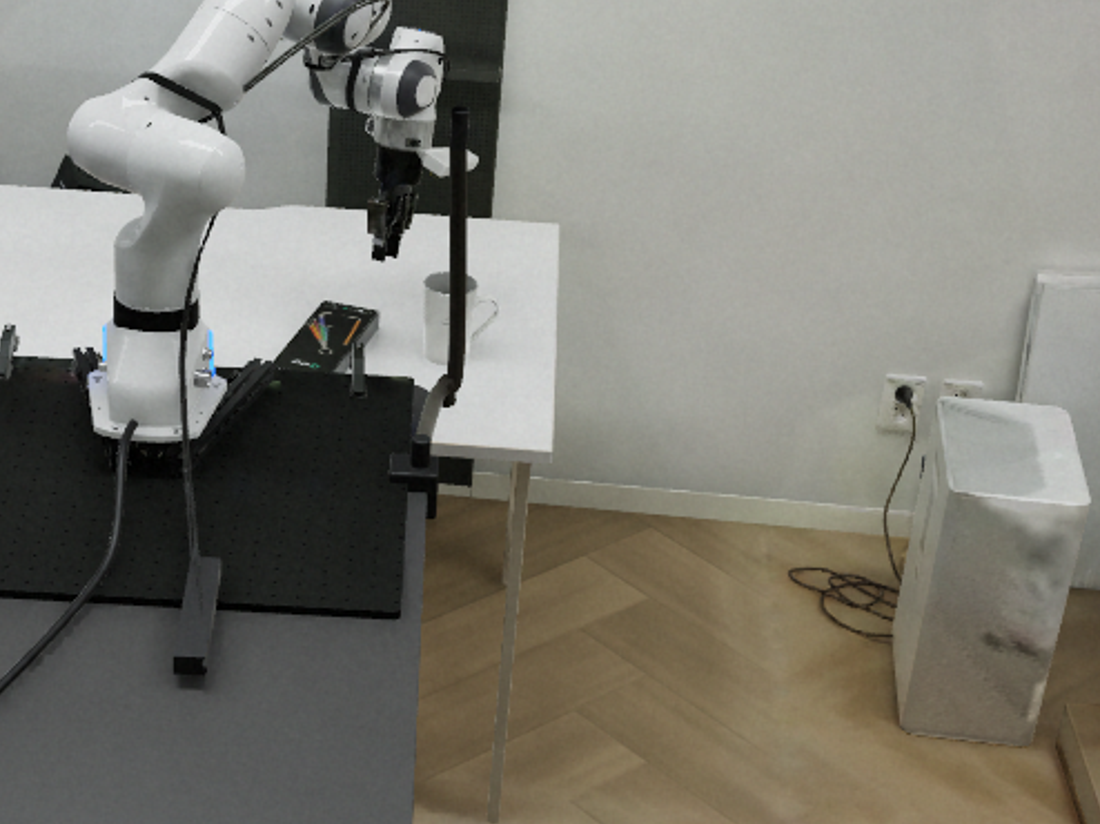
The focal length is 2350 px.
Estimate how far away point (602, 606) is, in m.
4.455
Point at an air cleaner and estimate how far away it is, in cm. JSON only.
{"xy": [1014, 491], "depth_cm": 391.6}
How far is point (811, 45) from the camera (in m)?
4.194
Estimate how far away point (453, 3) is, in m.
4.221
